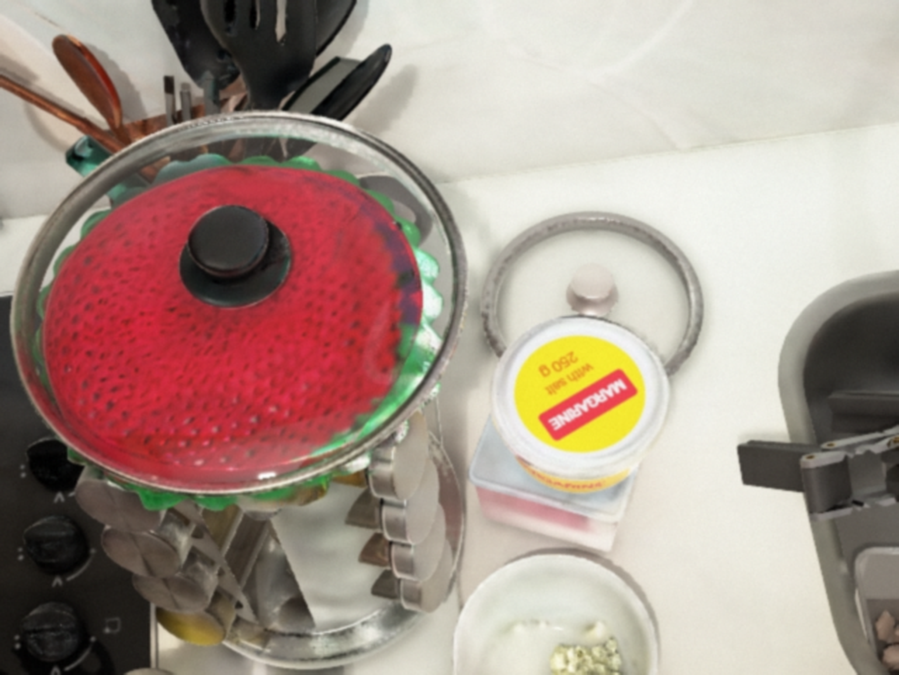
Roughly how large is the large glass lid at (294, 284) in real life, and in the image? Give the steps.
Real size ≈ 23.7 cm
Edge pixels: (19, 377), (459, 230)
Apparent size = √((459 - 19)² + (377 - 230)²) = 464 px
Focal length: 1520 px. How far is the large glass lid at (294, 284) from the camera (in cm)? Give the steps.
Depth = focal length × real size / apparent size = 1520 × 23.7 / 464 = 77.6 cm
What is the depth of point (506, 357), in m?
0.96
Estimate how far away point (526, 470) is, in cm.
96.9
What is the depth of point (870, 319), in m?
1.14
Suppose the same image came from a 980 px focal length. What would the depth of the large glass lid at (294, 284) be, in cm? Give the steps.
Depth = focal length × real size / apparent size = 980 × 23.7 / 464 = 50.1 cm
